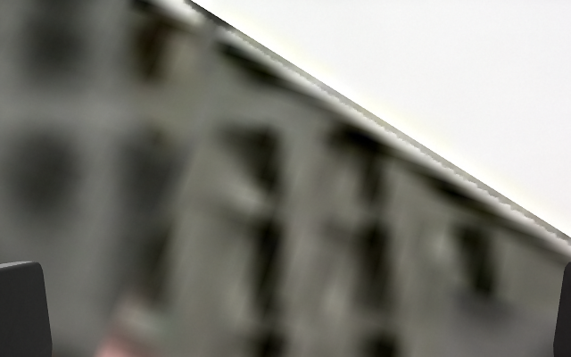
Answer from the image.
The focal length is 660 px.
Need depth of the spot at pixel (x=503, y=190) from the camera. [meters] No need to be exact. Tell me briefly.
Looks like 0.20 m.

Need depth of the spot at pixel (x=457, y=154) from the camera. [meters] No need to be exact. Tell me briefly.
Looks like 0.20 m.

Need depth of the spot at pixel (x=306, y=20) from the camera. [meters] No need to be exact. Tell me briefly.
Looks like 0.21 m.

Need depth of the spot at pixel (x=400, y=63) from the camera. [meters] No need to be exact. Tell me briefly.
Looks like 0.21 m.

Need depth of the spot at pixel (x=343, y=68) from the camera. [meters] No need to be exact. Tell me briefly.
Looks like 0.21 m.

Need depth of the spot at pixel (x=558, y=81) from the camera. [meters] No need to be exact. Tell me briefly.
Looks like 0.21 m.

